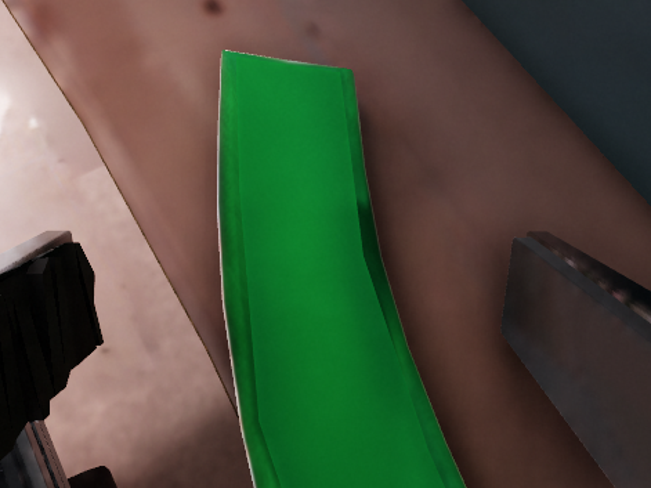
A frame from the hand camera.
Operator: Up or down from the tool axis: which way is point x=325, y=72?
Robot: Up.
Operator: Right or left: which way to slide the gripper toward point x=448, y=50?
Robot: Right.
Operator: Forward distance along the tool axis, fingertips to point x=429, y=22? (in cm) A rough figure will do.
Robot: 6 centimeters.
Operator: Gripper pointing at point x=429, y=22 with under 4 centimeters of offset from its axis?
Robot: No.
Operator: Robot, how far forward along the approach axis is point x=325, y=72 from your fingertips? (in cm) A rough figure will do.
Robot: 3 centimeters.
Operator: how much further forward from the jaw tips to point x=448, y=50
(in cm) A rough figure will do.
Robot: 5 centimeters.
